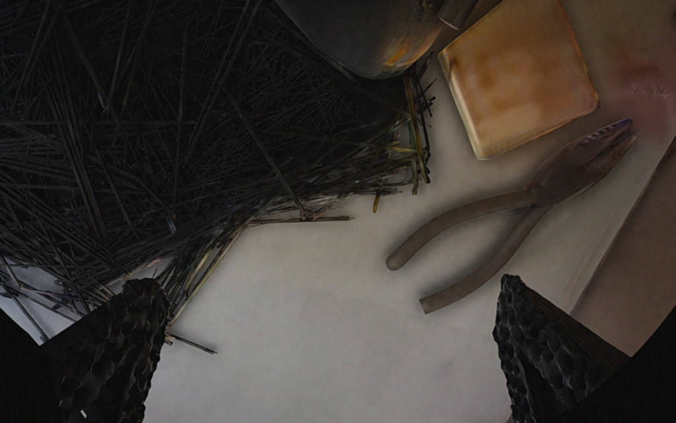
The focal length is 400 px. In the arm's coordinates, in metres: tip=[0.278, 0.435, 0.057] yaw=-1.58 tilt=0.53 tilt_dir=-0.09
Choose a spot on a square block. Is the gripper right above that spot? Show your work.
Square block: at (495, 87)
Spot straight below the gripper: (323, 225)
Offset right in the image ≈ 0.091 m
Offset up in the image ≈ 0.076 m
Image right, in the arm's axes = (cos(yaw), sin(yaw)) = (cos(-1.58), sin(-1.58)) = (-0.009, -1.000)
Image up, in the arm's axes = (-sin(yaw), cos(yaw)) = (1.000, -0.009)
Move = offset right · image right + offset up · image up = 0.091 · (-0.009, -1.000) + 0.076 · (1.000, -0.009) = (0.075, -0.092) m
Goal = tip + move = (0.278, 0.435) + (0.075, -0.092) = (0.353, 0.343) m
Length of the move = √(0.075² + (-0.092)²) = 0.119 m
Lined up (within 0.02 m)? 0.119 ≥ 0.02, so no
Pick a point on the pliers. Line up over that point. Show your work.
Pliers: at (544, 189)
Spot straight below the gripper: (323, 225)
Offset right in the image ≈ 0.123 m
Offset up in the image ≈ 0.021 m
Image right, in the arm's axes = (cos(yaw), sin(yaw)) = (cos(-1.58), sin(-1.58)) = (-0.009, -1.000)
Image up, in the arm's axes = (-sin(yaw), cos(yaw)) = (1.000, -0.009)
Move = offset right · image right + offset up · image up = 0.123 · (-0.009, -1.000) + 0.021 · (1.000, -0.009) = (0.020, -0.123) m
Goal = tip + move = (0.278, 0.435) + (0.020, -0.123) = (0.298, 0.312) m
Length of the move = √(0.020² + (-0.123)²) = 0.125 m
Lined up before moving (within 0.02 m)? 0.125 ≥ 0.02, so no
